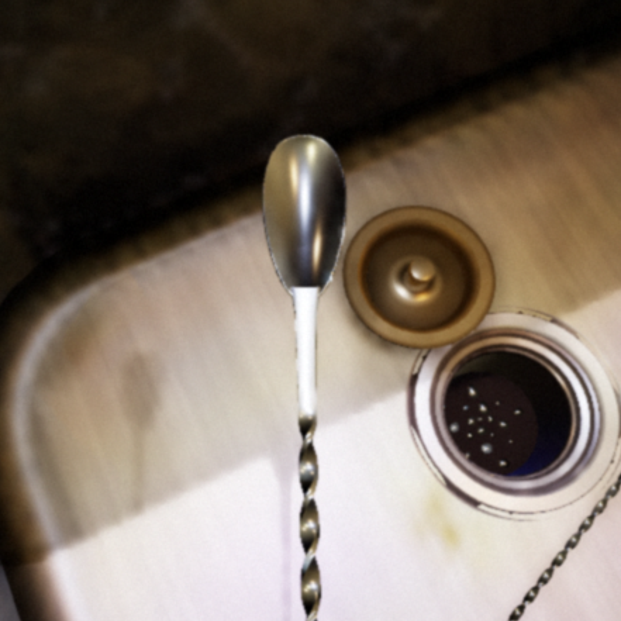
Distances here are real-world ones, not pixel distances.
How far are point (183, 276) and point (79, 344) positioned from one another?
68 millimetres

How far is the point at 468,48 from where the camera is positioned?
1.085 feet

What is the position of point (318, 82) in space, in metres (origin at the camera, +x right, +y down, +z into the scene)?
(0.003, -0.109, 0.296)

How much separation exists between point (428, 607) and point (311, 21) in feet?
0.890

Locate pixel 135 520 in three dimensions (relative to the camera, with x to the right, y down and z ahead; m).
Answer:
(-0.087, 0.105, 0.284)

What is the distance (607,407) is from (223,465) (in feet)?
0.667

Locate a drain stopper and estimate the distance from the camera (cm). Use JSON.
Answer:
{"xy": [434, 275], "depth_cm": 33.3}

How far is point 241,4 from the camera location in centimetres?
23.5

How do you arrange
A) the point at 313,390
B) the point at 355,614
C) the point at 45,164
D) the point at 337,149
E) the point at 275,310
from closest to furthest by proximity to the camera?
1. the point at 313,390
2. the point at 45,164
3. the point at 355,614
4. the point at 275,310
5. the point at 337,149

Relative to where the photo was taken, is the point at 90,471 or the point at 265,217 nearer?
the point at 265,217

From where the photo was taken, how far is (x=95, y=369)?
1.014 ft

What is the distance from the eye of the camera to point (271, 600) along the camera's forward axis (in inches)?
10.88

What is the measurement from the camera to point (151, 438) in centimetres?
29.9

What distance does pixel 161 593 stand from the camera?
273mm

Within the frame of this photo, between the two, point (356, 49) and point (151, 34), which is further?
point (356, 49)

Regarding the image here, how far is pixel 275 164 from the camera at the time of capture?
0.462 ft

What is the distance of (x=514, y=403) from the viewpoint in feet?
1.215

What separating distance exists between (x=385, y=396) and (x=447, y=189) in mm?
129

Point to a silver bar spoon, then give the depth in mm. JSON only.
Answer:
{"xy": [310, 206], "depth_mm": 142}
